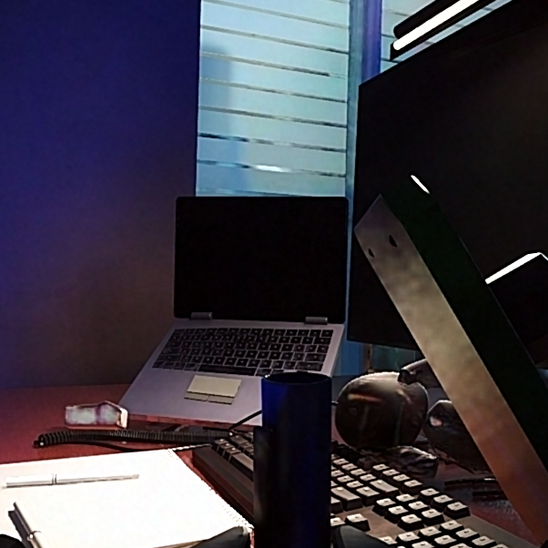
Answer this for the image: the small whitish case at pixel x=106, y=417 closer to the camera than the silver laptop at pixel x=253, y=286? yep
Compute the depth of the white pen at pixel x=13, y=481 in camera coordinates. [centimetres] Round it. Roughly 69 centimetres.
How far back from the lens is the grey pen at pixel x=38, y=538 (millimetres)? Its depth is about 531 millimetres.
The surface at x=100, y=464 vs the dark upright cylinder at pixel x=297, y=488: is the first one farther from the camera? yep
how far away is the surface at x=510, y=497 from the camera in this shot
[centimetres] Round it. Looks like 14 centimetres.
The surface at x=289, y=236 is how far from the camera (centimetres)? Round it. Approximately 111 centimetres.
